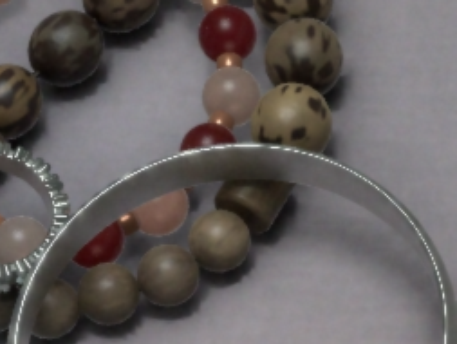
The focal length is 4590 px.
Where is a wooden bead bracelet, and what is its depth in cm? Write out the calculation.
Pixel: (174, 276)
Endpoints: (39, 337), (292, 190)
Size in the image = sqrt((292 - 39)^2 + (337 - 190)^2) = 293 px
Actual size: about 3.9 cm
Distance from the camera = focal length * actual size / size in the image = 4590 * 3.9 / 293 = 61.1 cm
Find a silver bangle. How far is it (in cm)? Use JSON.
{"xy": [333, 178], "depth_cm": 59.9}
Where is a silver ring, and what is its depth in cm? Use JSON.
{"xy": [4, 162], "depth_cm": 61.3}
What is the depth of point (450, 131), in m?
0.62
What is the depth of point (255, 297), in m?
0.61
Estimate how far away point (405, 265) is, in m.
0.60
